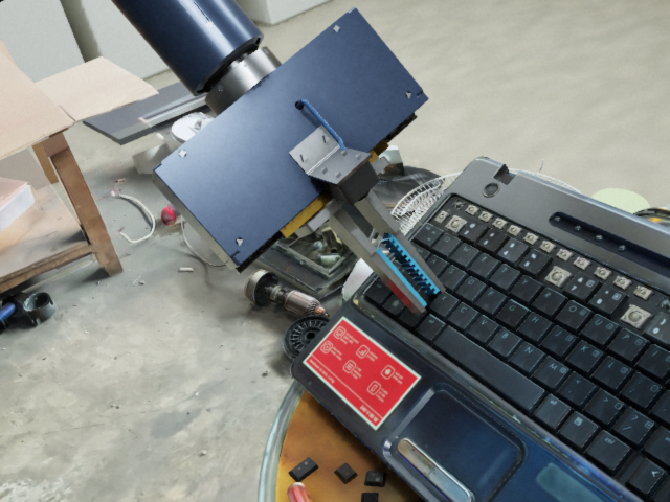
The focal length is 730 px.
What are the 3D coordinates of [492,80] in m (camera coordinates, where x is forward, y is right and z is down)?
(2.244, 0.485, -0.527)

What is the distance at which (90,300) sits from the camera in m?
1.681

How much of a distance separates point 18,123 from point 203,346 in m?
0.573

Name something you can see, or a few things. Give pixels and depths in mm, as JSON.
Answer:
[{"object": "flattened carton", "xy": [97, 93], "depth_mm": 1504}, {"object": "motor armature", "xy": [297, 302], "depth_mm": 1461}]

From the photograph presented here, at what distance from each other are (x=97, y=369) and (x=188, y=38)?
119.1 centimetres

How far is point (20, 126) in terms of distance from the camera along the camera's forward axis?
142.6 centimetres

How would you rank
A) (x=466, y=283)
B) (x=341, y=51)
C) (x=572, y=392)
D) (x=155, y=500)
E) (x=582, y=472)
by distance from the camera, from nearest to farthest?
(x=582, y=472)
(x=572, y=392)
(x=341, y=51)
(x=466, y=283)
(x=155, y=500)

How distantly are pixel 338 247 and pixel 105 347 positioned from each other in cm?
53.9

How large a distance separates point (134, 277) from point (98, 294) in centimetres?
8.9

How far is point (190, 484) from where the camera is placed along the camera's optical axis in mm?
1202

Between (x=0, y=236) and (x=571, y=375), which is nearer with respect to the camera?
(x=571, y=375)

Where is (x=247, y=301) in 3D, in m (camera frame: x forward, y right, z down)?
(1.570, -0.188, 0.109)

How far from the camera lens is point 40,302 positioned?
5.511ft

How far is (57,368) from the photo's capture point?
4.938 feet

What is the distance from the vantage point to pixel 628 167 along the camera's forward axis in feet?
5.640

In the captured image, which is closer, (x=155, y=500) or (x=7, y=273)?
(x=155, y=500)

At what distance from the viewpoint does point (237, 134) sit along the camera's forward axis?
423mm

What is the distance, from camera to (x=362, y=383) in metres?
0.493
